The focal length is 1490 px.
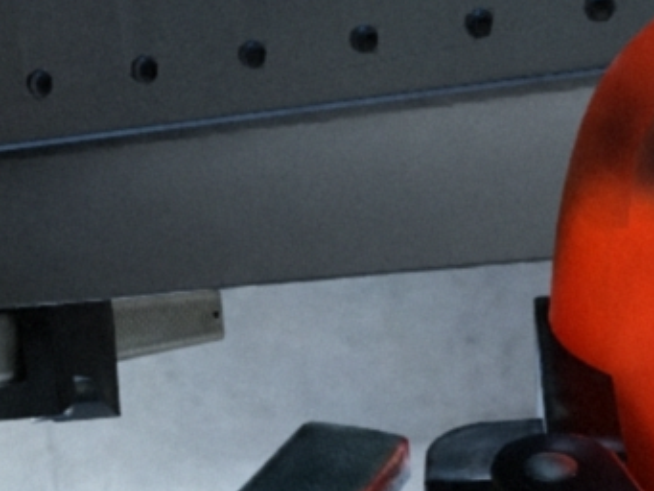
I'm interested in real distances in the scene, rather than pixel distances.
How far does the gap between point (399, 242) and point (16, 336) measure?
0.417ft

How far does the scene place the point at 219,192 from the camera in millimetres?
345

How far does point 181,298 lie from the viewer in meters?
0.525

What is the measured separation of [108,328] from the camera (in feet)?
1.462

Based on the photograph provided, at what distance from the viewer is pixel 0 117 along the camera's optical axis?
13.63 inches

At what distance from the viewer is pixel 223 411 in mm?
1110

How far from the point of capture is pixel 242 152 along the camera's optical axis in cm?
34.4

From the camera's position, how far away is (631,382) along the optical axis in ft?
0.479

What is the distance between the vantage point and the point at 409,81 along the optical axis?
319 mm

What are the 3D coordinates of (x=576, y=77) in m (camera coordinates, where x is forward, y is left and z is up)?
(0.322, -0.054, 0.036)

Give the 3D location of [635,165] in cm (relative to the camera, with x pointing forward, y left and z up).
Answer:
(14.5, -3.0, 0.8)

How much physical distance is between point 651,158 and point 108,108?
21.2cm

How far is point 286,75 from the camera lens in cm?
32.7

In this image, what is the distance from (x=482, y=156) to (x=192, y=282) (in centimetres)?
7.4

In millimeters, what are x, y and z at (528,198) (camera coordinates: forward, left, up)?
(325, -44, 10)
